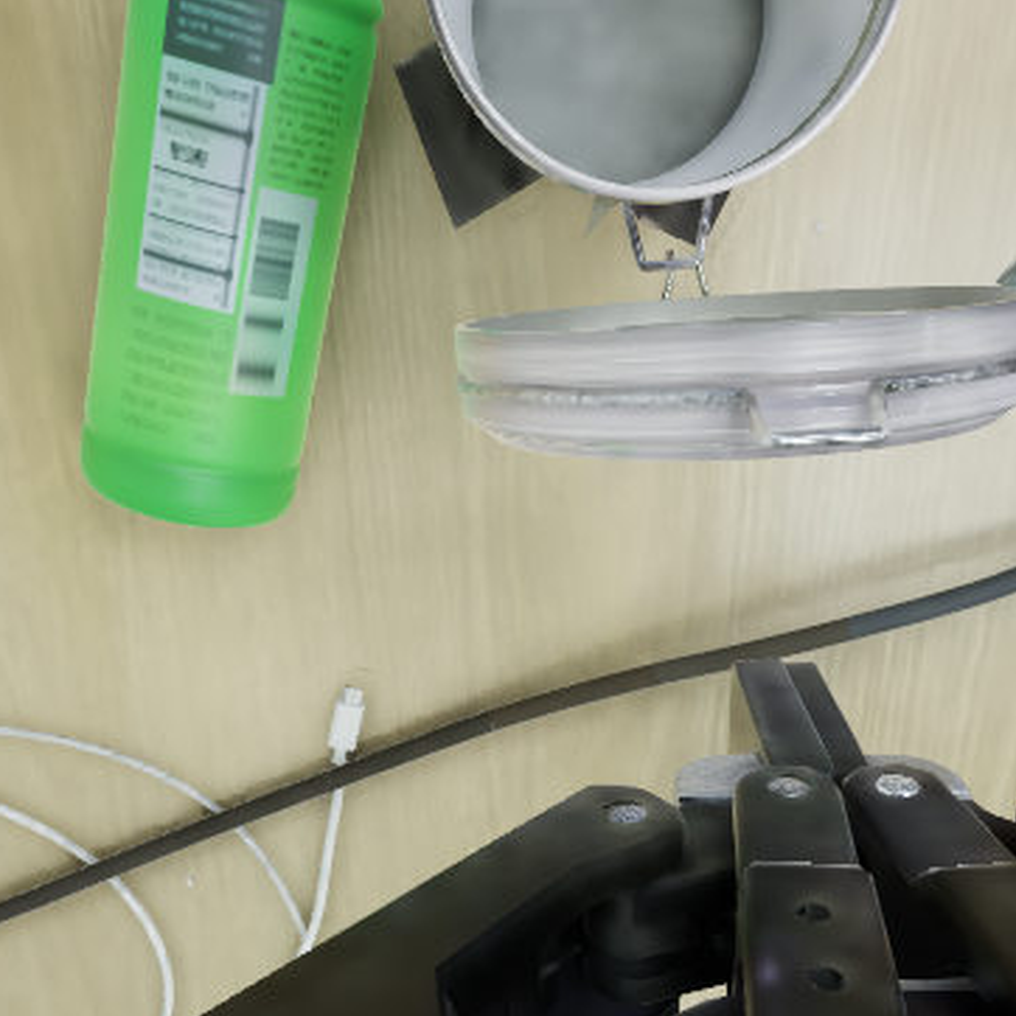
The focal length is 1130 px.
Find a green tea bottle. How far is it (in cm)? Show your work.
Location: (284, 133)
Edge pixels: (104, 239), (336, 265)
Size in pixels = √((336 − 104)² + (265 − 239)²) = 233 px
Physical size ≈ 6.4 cm
Distance = focal length × physical size / size in pixels = 1130 × 6.4 / 233 = 31.0 cm
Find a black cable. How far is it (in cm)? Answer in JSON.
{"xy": [621, 686], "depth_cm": 40.5}
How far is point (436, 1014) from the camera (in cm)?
9.2
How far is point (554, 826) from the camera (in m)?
0.119
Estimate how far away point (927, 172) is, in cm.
35.8
